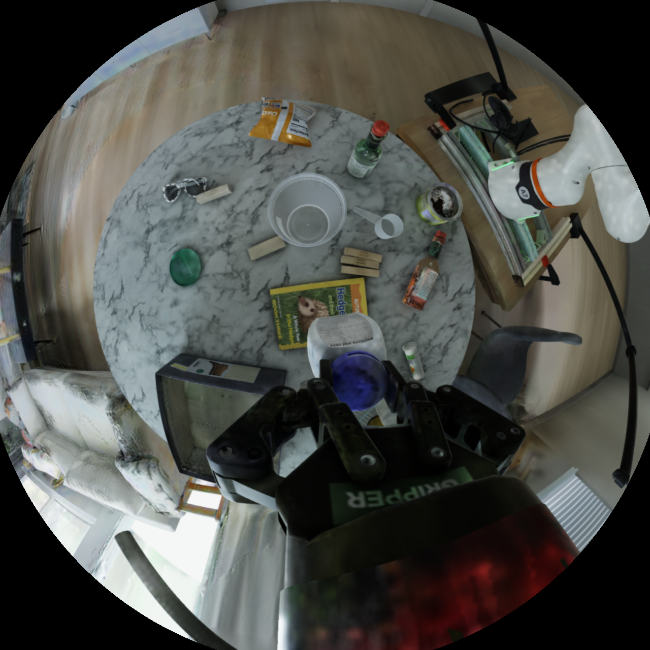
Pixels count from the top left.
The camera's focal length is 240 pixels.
Need depth of the green disc at (192,266) from the camera.
(A) 4.1 inches (B) 17.5 inches (C) 2.0 inches (D) 8.5 inches
B
Compared with the chair at (498,347), is the green bottle at (358,167) farther from the camera?
(A) Yes (B) No
B
I need the actual distance from the chair at (498,347) to the spot at pixel (112,279), not the on-screen one.
(A) 56.7 inches (B) 35.7 inches
A
Is the white checkered sunglasses at (171,193) out past 36 inches from the camera?
(A) No (B) Yes
A
Say how much deeper the spot at pixel (403,351) sits than the red sauce bottle at (428,274).
(A) 3.5 inches (B) 1.8 inches
A
Is the plastic container at (305,205) more than 8.8 inches from where the picture was taken?
(A) Yes (B) No
A
what depth is the spot at pixel (183,374) at
(A) 16.0 inches (B) 22.8 inches (C) 46.6 inches (D) 32.6 inches
A
Let me check the distance from the green bottle at (358,167) to the plastic container at (305,205).
(A) 2.6 inches (B) 5.2 inches (C) 3.7 inches (D) 7.4 inches
B
